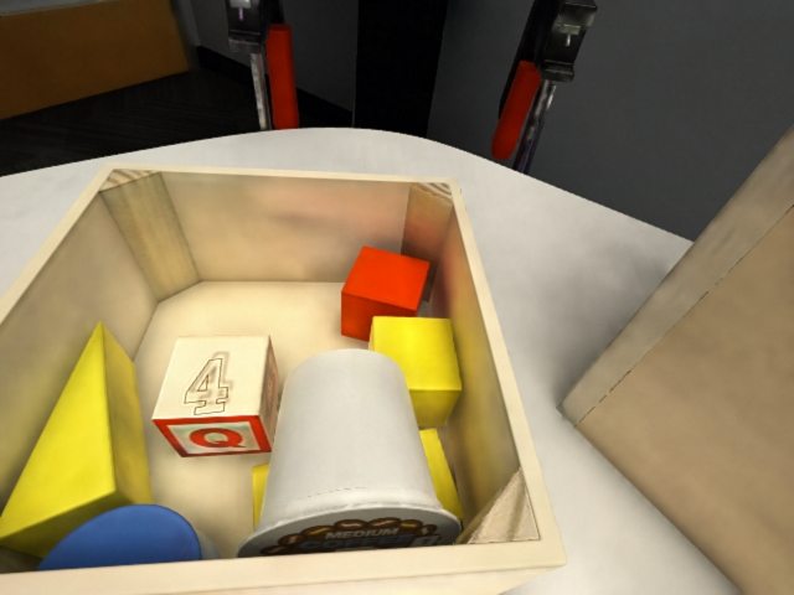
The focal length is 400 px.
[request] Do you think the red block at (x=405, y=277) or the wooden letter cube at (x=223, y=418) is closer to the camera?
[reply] the wooden letter cube
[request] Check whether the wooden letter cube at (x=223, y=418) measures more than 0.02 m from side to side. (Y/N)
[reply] Y
